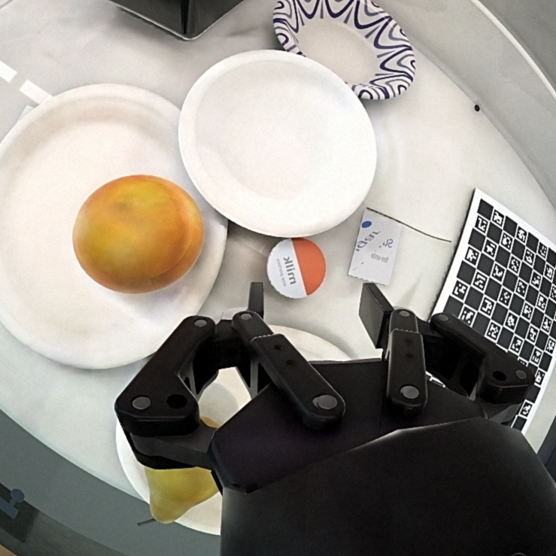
From the lens, the mango near x=151, y=221 is about 16 cm away.
The photo places the patterned bowl near x=344, y=17 at a depth of 24 cm.
The camera sees point x=454, y=239 at a depth of 29 cm.
The front-to-back separation from point x=224, y=490 back to the sugar packet near x=373, y=267 is 20 cm.
The z-distance from the camera to point x=17, y=188 is 18 cm.
